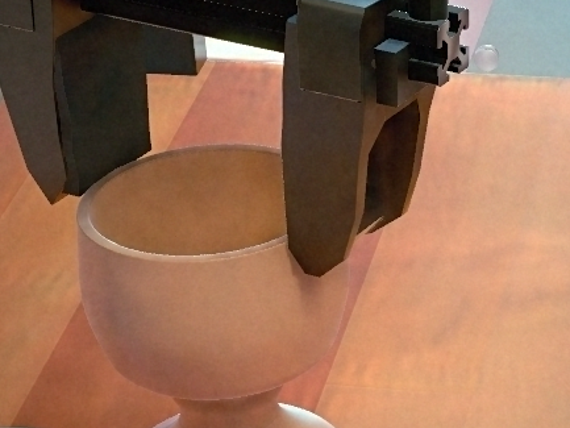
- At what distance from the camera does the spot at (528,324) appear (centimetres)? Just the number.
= 57.7
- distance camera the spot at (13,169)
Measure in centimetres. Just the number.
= 65.6
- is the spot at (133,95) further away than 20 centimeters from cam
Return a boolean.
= true
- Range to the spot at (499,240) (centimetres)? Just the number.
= 61.3
